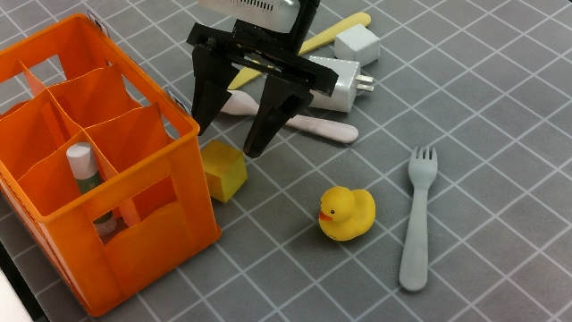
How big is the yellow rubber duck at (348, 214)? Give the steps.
Actual span ≈ 4.7 cm
Edge pixels: (320, 211), (374, 217)
Apparent span = √((374 − 320)² + (217 − 211)²) = 54 px
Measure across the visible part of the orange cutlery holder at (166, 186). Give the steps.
Actual span ≈ 23.5 cm
Edge pixels: (23, 39), (173, 269)
Apparent span = √((173 − 23)² + (269 − 39)²) = 275 px
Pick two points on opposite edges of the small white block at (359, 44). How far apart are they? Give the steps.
Actual span ≈ 4.8 cm
Edge pixels: (336, 57), (377, 36)
Apparent span = √((377 − 336)² + (57 − 36)²) = 46 px
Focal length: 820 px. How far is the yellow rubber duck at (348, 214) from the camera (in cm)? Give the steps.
Distance from the camera = focal length × actual span / apparent span = 820 × 4.7 / 54 = 71.4 cm
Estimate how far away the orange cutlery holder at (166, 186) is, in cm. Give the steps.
Distance from the camera = focal length × actual span / apparent span = 820 × 23.5 / 275 = 70.1 cm
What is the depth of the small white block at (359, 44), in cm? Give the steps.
Distance from the camera = focal length × actual span / apparent span = 820 × 4.8 / 46 = 85.6 cm
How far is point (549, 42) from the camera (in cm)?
82.5
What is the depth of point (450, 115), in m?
0.77
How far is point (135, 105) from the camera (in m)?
0.72
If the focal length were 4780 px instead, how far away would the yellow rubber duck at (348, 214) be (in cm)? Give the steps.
Distance from the camera = focal length × actual span / apparent span = 4780 × 4.7 / 54 = 416.0 cm
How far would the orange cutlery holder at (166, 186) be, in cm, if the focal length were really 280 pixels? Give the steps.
Distance from the camera = focal length × actual span / apparent span = 280 × 23.5 / 275 = 23.9 cm
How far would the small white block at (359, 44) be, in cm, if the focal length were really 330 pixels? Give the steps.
Distance from the camera = focal length × actual span / apparent span = 330 × 4.8 / 46 = 34.4 cm
